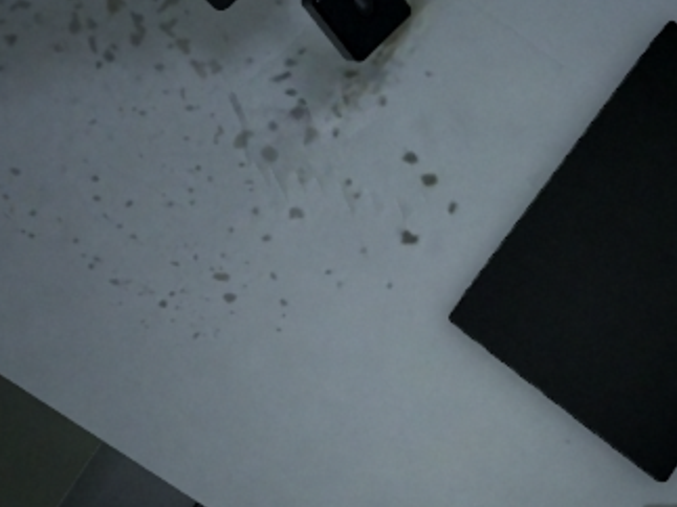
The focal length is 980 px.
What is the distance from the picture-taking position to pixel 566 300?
73.4cm

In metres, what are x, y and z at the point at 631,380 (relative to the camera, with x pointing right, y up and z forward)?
(0.226, -0.097, 0.727)

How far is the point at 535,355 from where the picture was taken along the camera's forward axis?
72.4 cm

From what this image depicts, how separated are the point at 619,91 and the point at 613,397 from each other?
0.799 ft

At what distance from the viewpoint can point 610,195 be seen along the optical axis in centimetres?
75.3

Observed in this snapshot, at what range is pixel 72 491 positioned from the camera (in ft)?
3.90

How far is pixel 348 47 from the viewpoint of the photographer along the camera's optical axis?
1.706 ft

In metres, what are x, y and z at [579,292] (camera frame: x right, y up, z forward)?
(0.185, -0.029, 0.736)

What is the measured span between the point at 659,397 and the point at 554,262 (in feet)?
0.43

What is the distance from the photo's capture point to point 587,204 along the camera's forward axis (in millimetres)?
750

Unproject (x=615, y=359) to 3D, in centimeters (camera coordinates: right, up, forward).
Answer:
(21.3, -8.1, 72.9)

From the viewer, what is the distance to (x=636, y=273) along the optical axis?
2.439 ft

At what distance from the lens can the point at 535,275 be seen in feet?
2.41

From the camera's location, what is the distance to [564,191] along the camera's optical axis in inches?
29.54

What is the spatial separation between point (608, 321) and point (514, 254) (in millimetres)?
90
